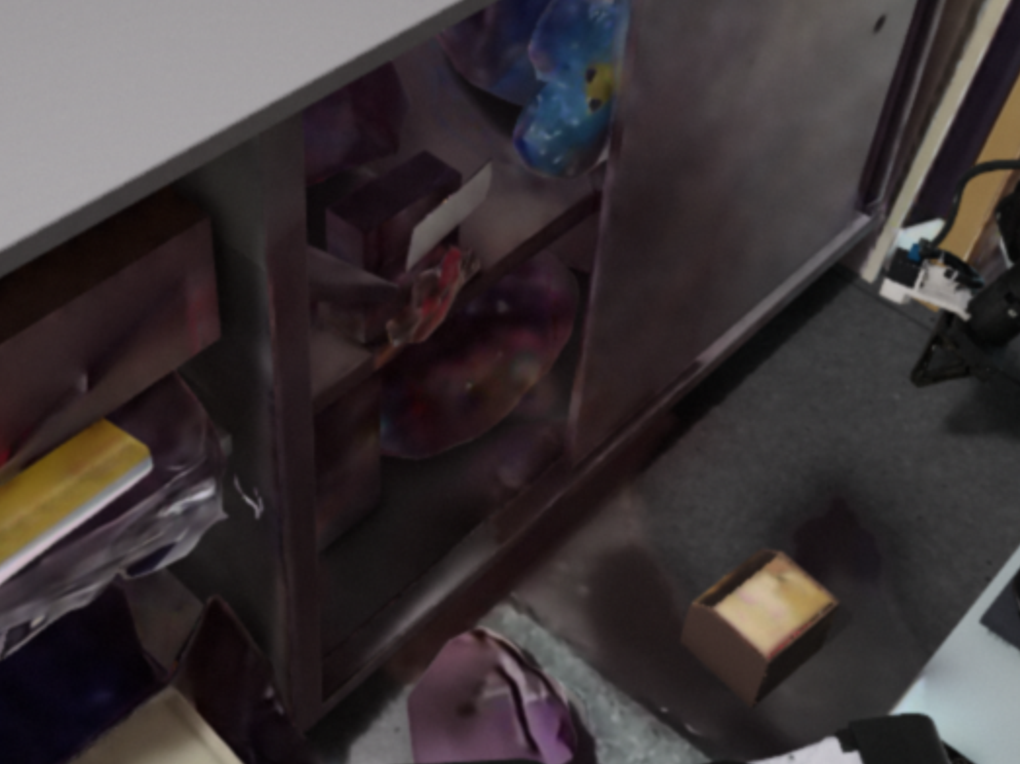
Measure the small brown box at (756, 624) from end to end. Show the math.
Actual span ≈ 13.7 cm
Opposite edges: (711, 670), (807, 574)
Span in pixels = sqrt((807 - 711)^2 + (670 - 574)^2) = 136 px
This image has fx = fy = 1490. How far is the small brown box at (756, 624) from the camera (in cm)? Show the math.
Distance from the camera = focal length * actual span / span in pixels = 1490 * 13.7 / 136 = 150.1 cm
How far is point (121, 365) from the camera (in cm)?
91.5
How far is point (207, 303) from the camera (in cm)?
95.1
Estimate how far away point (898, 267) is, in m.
1.487
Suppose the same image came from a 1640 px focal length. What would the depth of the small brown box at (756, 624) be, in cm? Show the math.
Distance from the camera = focal length * actual span / span in pixels = 1640 * 13.7 / 136 = 165.2 cm
